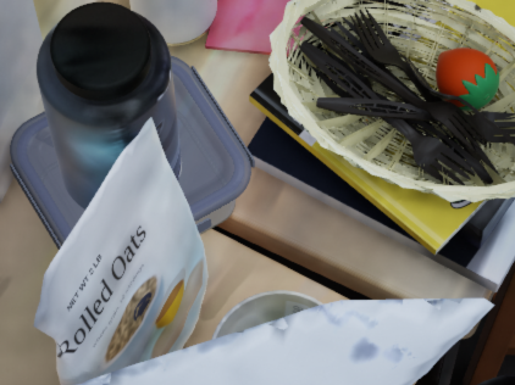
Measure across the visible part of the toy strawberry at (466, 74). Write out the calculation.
Physical size: about 5.1 cm
Opposite edges: (437, 60), (497, 89)
Apparent size = sqrt((497 - 437)^2 + (89 - 60)^2) = 67 px
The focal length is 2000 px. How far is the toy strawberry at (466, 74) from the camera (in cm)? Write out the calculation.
Distance = focal length * physical size / apparent size = 2000 * 5.1 / 67 = 152.2 cm
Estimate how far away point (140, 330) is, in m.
1.395
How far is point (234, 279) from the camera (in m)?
1.545
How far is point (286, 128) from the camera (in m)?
1.521
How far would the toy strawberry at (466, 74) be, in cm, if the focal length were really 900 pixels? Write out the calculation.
Distance = focal length * physical size / apparent size = 900 * 5.1 / 67 = 68.5 cm
